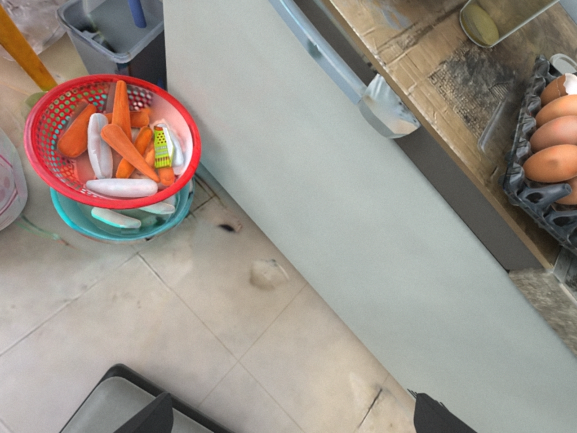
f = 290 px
To center on the point at column 509, row 241, the arm must translate right.
Getting the TCP in line with the curved gray bar located at column 289, row 8 takes 0.0 cm to the left and 25.0 cm up.
Lining the jaws up with the point at column 563, row 193 requires a translation of 29.1 cm to the right and 4.4 cm up.
The Euclidean distance from the gripper fingertips to the point at column 412, row 91 is 37.2 cm.
Depth-wise, along the approach, the curved gray bar located at column 289, row 8 lies in front of the fingers by 30.1 cm.
Measured along the approach axis, the fingertips are short of the point at column 563, row 193 by 21.5 cm.
